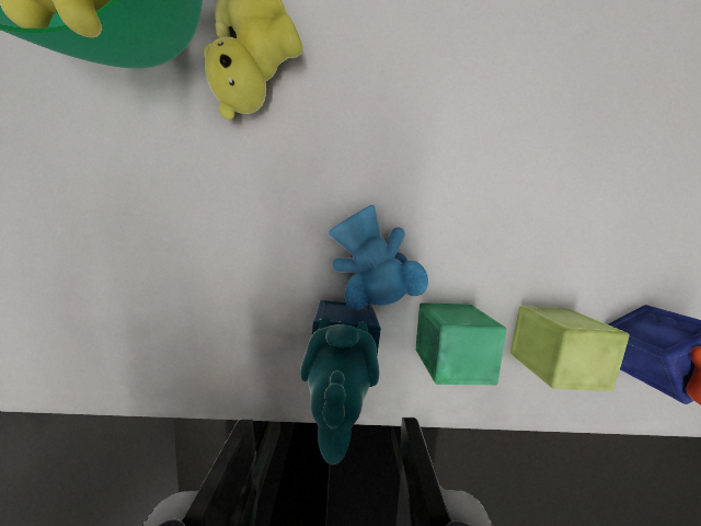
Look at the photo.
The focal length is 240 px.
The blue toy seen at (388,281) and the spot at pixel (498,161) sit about 15 centimeters from each other.
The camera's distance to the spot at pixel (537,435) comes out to 101 centimeters.
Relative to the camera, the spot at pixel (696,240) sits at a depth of 24 centimeters.
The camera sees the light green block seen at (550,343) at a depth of 20 centimeters.
